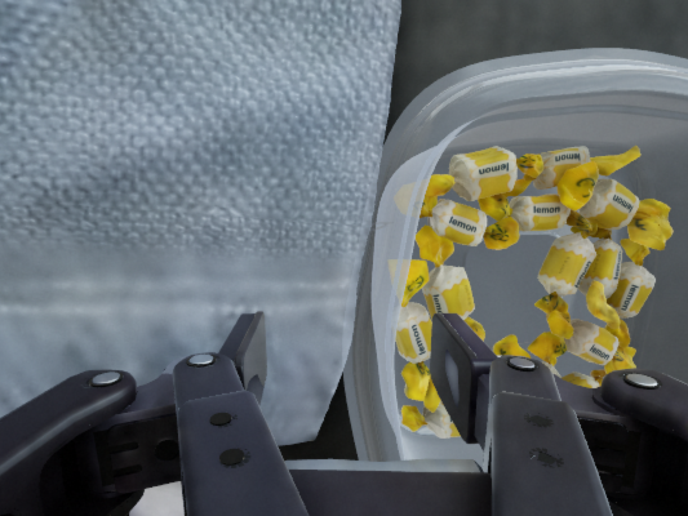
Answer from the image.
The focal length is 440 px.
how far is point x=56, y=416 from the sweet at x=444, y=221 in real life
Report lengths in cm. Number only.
13.9
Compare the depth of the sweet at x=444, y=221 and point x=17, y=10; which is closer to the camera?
point x=17, y=10
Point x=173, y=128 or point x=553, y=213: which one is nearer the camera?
point x=173, y=128
